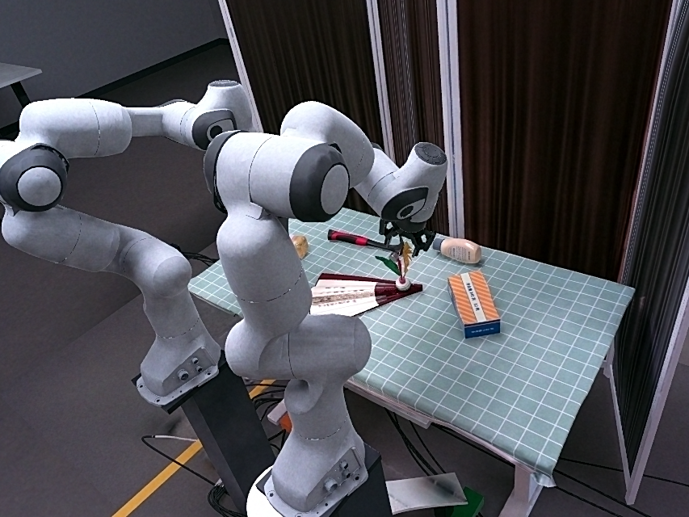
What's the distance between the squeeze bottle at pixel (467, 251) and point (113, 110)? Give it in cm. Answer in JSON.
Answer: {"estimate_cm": 98}
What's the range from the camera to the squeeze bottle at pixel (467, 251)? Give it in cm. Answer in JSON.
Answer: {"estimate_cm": 155}
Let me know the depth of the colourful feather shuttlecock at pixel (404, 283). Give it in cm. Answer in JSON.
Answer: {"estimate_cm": 150}
